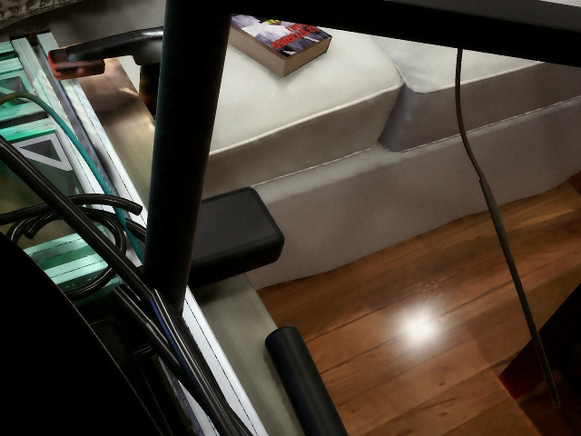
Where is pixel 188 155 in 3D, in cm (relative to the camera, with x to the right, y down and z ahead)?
(-5.2, -3.2, 41.1)

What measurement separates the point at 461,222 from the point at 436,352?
332 mm

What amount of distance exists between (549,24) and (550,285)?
138.5 cm

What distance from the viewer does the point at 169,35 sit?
0.357 meters

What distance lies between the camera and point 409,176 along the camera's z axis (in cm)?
141.0

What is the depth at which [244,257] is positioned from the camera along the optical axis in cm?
61.4

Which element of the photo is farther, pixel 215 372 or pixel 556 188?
pixel 556 188

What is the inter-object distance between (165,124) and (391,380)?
1130 mm

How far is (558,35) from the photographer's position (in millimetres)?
355

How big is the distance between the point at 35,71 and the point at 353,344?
936 millimetres

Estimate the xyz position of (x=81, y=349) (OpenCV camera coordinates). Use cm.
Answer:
(-12.5, 7.8, 47.6)

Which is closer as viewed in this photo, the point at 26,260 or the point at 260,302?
the point at 26,260

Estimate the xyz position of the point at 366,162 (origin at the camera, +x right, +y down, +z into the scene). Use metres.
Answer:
(0.124, -0.091, 1.317)

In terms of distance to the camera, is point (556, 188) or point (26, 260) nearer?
point (26, 260)

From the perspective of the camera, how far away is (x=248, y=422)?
520 mm

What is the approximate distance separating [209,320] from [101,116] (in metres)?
0.226

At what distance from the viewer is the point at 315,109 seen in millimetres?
1156

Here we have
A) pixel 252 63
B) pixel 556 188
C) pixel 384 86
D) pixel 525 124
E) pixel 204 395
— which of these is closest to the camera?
pixel 204 395

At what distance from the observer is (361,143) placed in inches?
51.22

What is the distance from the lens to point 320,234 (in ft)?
4.625

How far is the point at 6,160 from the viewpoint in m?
0.492

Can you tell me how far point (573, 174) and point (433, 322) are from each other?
55.0cm

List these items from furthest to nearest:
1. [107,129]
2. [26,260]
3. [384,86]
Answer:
[384,86] > [107,129] > [26,260]
